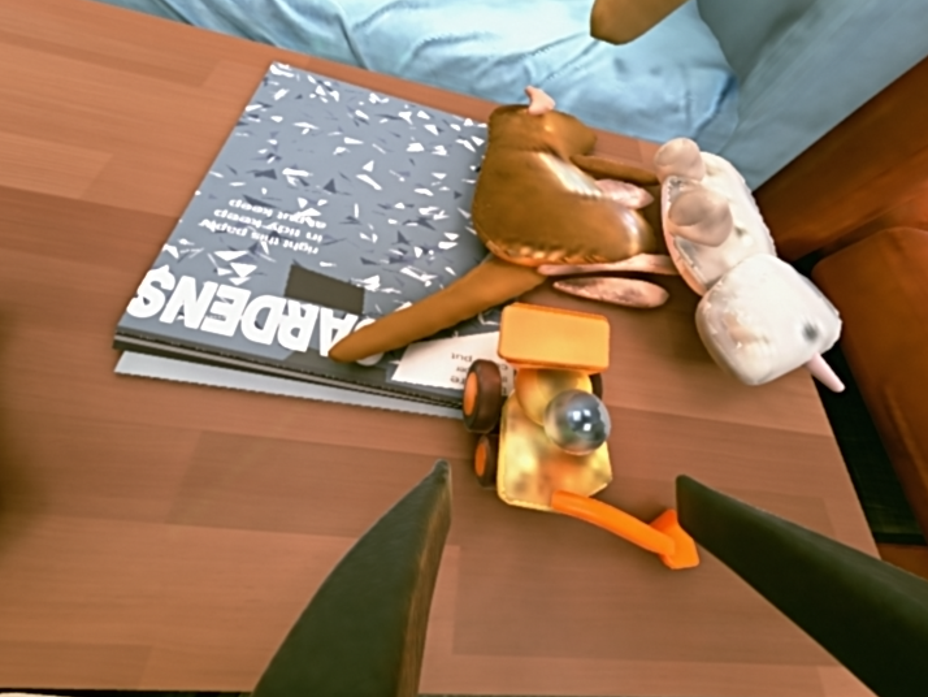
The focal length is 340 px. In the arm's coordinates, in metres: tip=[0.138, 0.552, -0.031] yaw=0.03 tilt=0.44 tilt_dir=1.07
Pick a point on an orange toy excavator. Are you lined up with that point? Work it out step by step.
Orange toy excavator: pixel (568, 418)
Where the gripper would land: (532, 493)
Error right in the picture ≈ 0.007 m
Error up in the picture ≈ 0.031 m
Picture right, in the arm's axes = (cos(yaw), sin(yaw)) = (cos(0.03), sin(0.03)) = (1.000, 0.030)
Picture up, in the arm's axes = (-sin(yaw), cos(yaw)) = (-0.030, 1.000)
Move = error right * picture right + error up * picture up = 0.007 * (1.000, 0.030) + 0.031 * (-0.030, 1.000) = (0.006, 0.031) m
New position = tip + move = (0.138, 0.552) + (0.006, 0.031) = (0.144, 0.583) m
Length of the move = sqrt(0.006^2 + 0.031^2) = 0.032 m
Lined up (within 0.02 m)? 0.032 >= 0.02, so no
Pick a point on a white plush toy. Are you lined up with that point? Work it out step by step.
White plush toy: pixel (767, 311)
Where the gripper would land: (532, 493)
Error right in the picture ≈ 0.157 m
Error up in the picture ≈ 0.108 m
Picture right, in the arm's axes = (cos(yaw), sin(yaw)) = (cos(0.03), sin(0.03)) = (1.000, 0.030)
Picture up, in the arm's axes = (-sin(yaw), cos(yaw)) = (-0.030, 1.000)
Move = error right * picture right + error up * picture up = 0.157 * (1.000, 0.030) + 0.108 * (-0.030, 1.000) = (0.154, 0.113) m
New position = tip + move = (0.138, 0.552) + (0.154, 0.113) = (0.292, 0.665) m
Length of the move = sqrt(0.154^2 + 0.113^2) = 0.191 m
Lined up (within 0.02 m)? 0.191 >= 0.02, so no
